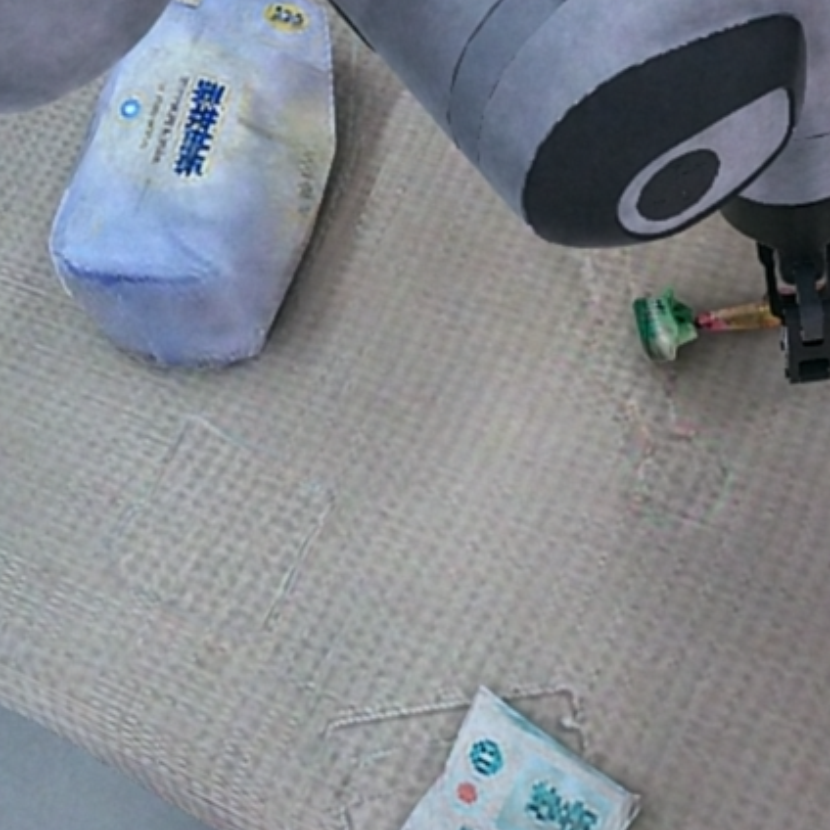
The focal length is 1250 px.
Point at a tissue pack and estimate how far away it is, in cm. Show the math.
Pixel: (233, 173)
Endpoints: (90, 122), (318, 206)
Apparent size = √((318 - 90)² + (206 - 122)²) = 243 px
Actual size ≈ 13.9 cm
Distance = focal length × actual size / apparent size = 1250 × 13.9 / 243 = 71.5 cm
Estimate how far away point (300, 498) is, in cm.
70.2
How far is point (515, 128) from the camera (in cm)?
39.8
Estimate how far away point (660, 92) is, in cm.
38.8
